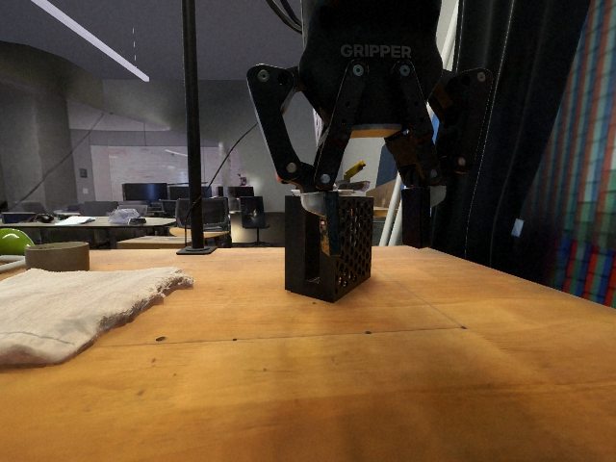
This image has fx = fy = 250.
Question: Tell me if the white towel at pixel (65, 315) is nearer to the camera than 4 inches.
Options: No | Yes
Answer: No

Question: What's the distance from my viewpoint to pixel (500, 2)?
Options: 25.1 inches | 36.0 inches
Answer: 25.1 inches

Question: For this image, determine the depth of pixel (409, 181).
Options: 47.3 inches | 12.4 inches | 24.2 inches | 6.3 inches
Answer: 6.3 inches

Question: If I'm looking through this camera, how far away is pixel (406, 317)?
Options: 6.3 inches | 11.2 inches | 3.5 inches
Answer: 11.2 inches

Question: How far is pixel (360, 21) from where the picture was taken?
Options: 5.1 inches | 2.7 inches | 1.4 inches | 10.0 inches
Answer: 5.1 inches

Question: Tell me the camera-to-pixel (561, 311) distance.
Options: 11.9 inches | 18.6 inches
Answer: 11.9 inches

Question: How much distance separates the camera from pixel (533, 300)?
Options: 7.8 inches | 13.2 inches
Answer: 13.2 inches

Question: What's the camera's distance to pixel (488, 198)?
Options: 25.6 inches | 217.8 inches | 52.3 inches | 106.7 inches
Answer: 25.6 inches

